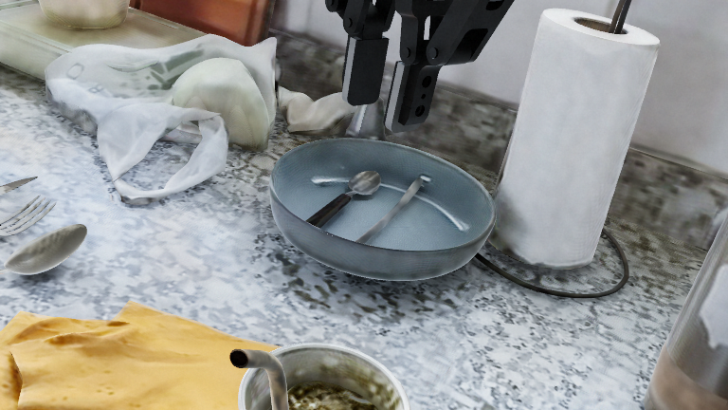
In this image, which is closer: the dark wire roll holder at (615, 242) or the paper towel roll at (569, 131)?
Answer:
paper towel roll
Find the real distance, not the image one, between the dark wire roll holder at (615, 242) and the white plastic bag at (223, 113). (in centimetres)
Answer:
38.5
Which object, the metal spoon at (58, 248) or the white plastic bag at (223, 113), has more distance to the camera?
Answer:
white plastic bag
The black handled spoon at (322, 216) is less than 30 cm from camera, true? Write 1 for yes and 0 for no.
Answer:
0
Please report the distance between the lens and the metal bombilla at (282, 400). (in centimetres)
Answer:
27.5
Which one is more distant from the lens: pixel (141, 139) or pixel (430, 1)?
Answer:
pixel (141, 139)
Work out how far pixel (558, 31) is from the camera's viewpoint. (in centimetres)
Answer:
54.4
I'd like the distance from the camera to pixel (483, 214). (in centimetres)
Answer:
61.7
